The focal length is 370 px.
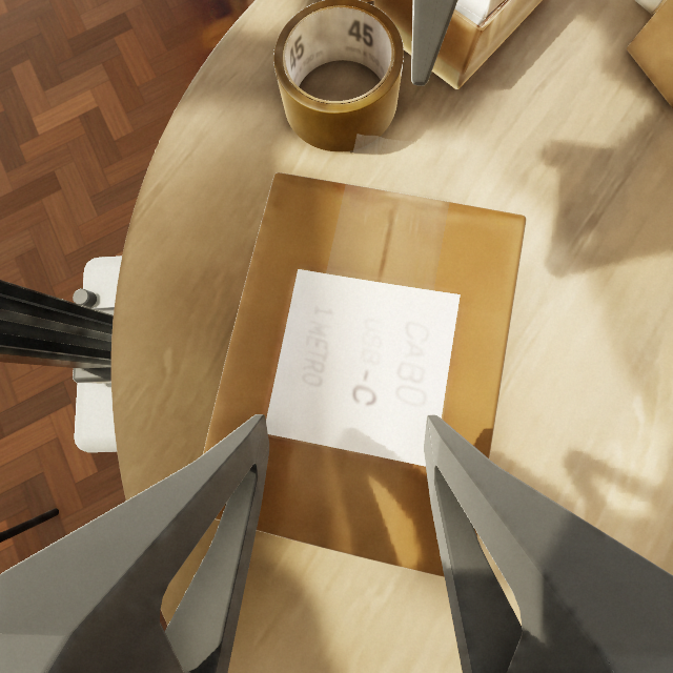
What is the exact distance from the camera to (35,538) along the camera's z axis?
1.013 m

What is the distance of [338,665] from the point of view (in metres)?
0.250

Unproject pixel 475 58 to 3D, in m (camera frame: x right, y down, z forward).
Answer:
(0.107, -0.213, 0.286)

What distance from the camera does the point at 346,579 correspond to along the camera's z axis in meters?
0.257

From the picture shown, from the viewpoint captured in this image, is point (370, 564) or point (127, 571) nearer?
point (127, 571)

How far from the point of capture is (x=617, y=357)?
0.886 ft

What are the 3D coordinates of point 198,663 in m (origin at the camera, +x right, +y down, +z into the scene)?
(-0.029, 0.069, 0.079)

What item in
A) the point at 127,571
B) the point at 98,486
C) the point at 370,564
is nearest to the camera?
the point at 127,571

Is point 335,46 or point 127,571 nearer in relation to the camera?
point 127,571

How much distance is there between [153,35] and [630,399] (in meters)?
1.629

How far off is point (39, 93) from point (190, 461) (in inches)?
61.13

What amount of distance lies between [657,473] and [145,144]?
141.0 centimetres

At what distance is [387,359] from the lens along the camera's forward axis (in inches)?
5.89

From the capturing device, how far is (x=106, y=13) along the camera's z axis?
1249mm

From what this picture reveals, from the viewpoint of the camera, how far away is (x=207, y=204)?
303 mm

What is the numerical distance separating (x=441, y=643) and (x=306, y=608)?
92 millimetres

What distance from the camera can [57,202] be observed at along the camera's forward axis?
3.793 ft
